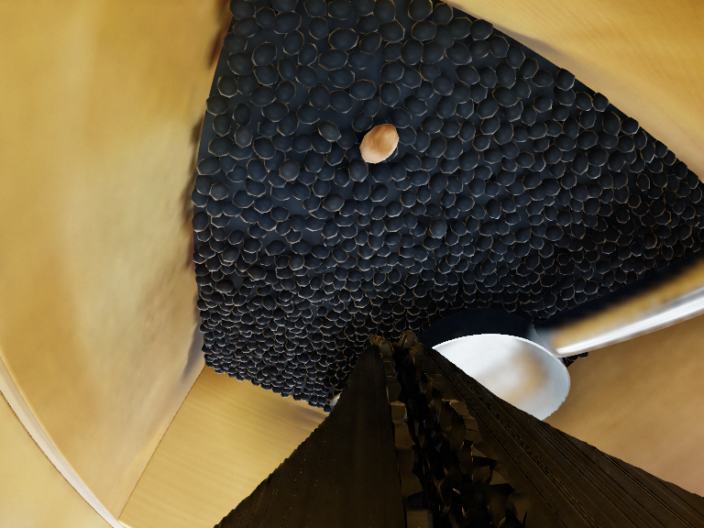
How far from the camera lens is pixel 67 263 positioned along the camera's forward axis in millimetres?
73

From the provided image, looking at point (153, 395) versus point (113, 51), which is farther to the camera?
point (153, 395)

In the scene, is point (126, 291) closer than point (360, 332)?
Yes

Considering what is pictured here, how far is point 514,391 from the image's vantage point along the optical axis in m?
0.203

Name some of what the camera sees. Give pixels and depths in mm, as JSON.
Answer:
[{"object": "tan oval bean", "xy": [383, 135], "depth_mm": 116}]

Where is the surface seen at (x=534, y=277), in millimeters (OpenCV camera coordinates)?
(96, 7, 173)

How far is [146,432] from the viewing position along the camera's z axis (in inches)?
7.06

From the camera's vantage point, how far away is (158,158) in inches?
3.88

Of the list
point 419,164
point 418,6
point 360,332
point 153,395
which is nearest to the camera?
point 418,6

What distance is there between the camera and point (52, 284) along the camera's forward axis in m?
0.069

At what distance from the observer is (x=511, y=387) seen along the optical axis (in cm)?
20.5

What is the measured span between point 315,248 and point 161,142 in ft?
0.290

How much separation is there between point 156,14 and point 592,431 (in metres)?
0.257

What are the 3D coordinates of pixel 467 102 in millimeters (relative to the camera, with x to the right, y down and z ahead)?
(42, -59, 118)

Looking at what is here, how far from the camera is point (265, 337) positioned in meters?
0.232

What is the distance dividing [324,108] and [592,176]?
0.113 meters

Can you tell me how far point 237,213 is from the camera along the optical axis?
0.143 metres

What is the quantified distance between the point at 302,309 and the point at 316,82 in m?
0.130
